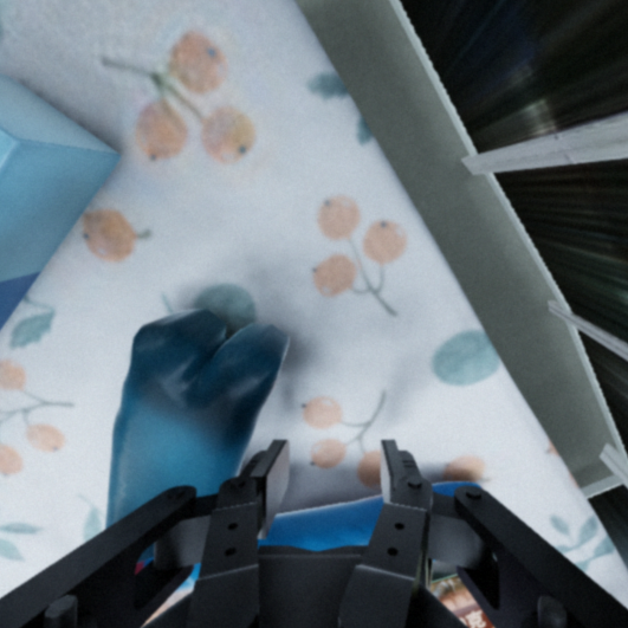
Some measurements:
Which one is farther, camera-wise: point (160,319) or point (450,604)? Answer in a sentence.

From the camera's viewpoint, the farther of point (160,319) and point (450,604) is point (450,604).

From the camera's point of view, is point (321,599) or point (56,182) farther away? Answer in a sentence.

Comparing point (56,182) with point (321,599), the object at greater depth is point (56,182).

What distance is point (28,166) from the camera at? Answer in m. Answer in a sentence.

Measured from the camera, point (28,166) is 0.113m away.

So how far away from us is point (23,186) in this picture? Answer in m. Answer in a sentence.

Measured from the camera, point (23,186) is 0.118m away.

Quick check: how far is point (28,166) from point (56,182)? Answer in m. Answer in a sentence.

The actual distance between point (28,166) and point (56,182) is close to 0.015m.

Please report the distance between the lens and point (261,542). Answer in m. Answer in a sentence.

The depth at point (261,542) is 0.155m.

